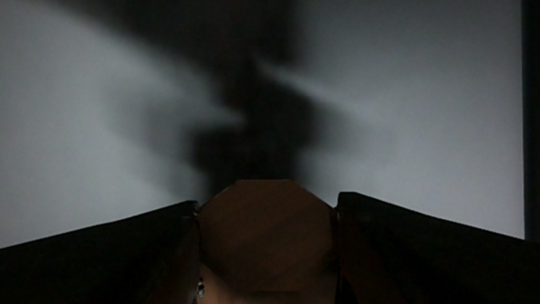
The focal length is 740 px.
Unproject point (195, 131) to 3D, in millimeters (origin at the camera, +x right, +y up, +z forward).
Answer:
(-14, 4, 136)

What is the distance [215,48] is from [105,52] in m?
0.02

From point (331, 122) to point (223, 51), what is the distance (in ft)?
0.08

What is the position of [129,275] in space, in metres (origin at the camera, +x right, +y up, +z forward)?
(-0.010, -0.009, 0.055)

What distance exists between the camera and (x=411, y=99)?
0.441 feet

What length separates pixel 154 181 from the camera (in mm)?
141

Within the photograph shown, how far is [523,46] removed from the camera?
0.13m

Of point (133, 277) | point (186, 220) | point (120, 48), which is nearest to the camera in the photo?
point (133, 277)

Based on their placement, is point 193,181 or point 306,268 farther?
point 193,181

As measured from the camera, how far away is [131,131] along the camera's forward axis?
136 mm

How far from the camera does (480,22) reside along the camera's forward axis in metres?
0.13

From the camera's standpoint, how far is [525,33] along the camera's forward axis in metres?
0.13

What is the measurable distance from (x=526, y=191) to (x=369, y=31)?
0.147ft

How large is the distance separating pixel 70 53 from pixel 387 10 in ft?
0.18

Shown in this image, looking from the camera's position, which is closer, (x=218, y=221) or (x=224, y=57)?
(x=218, y=221)

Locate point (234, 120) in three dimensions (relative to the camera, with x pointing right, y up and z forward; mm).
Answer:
(-6, 6, 136)

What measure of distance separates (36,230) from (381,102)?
7.1 centimetres

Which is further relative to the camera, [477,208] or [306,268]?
[477,208]

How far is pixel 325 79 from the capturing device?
0.435ft

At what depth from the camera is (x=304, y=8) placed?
0.416 feet

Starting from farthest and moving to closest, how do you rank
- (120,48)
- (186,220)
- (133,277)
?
(120,48)
(186,220)
(133,277)

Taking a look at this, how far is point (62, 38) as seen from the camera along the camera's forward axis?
0.421 ft
